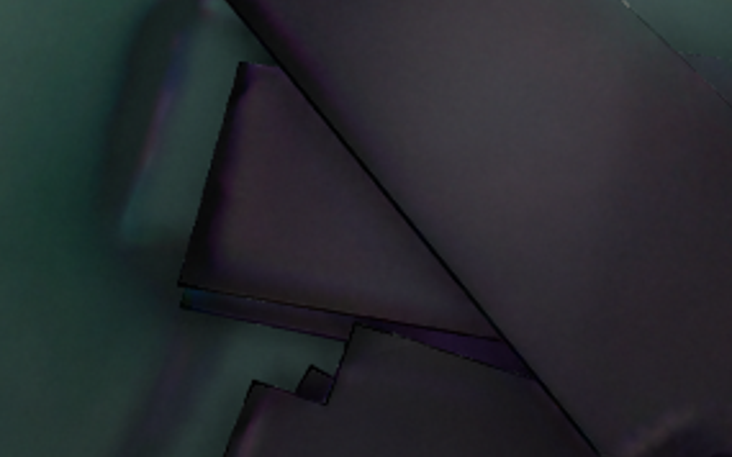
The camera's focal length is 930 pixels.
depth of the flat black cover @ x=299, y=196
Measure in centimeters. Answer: 18.6 centimetres.
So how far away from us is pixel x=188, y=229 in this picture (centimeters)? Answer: 19.3 centimetres.
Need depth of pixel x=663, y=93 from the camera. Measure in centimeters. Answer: 17.8 centimetres.
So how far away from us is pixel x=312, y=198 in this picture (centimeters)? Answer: 18.5 centimetres.
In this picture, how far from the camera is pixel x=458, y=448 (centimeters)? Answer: 16.6 centimetres.
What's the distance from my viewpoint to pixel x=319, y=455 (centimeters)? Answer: 16.8 centimetres.
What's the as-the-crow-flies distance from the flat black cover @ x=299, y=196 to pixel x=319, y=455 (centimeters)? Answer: 4.9 centimetres.
